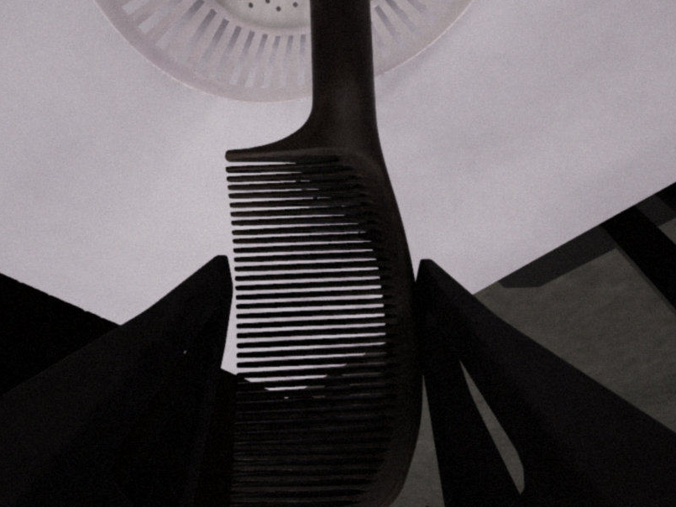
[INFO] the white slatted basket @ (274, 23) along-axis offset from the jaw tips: 157 mm
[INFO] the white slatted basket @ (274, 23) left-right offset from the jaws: Left by 30 mm
